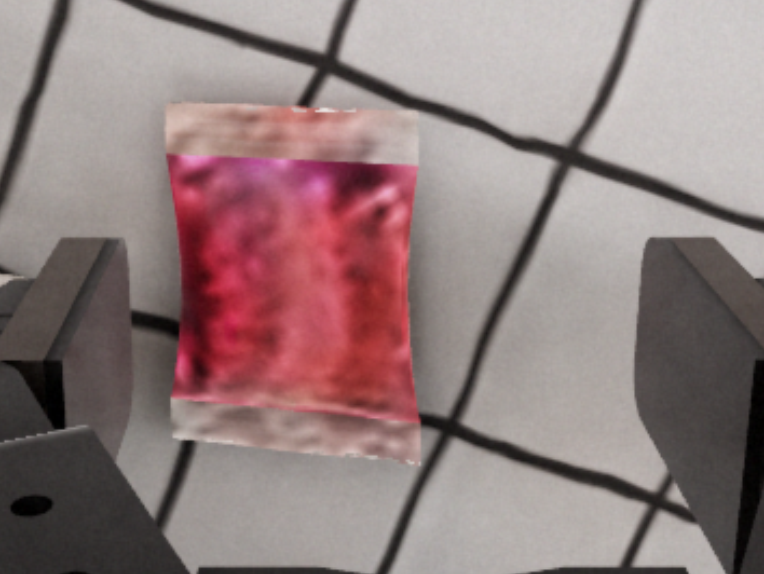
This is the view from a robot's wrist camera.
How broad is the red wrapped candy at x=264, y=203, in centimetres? 3.2 centimetres
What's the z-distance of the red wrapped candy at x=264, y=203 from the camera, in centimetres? 18.4 centimetres
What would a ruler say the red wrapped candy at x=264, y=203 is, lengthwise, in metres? 0.054 metres
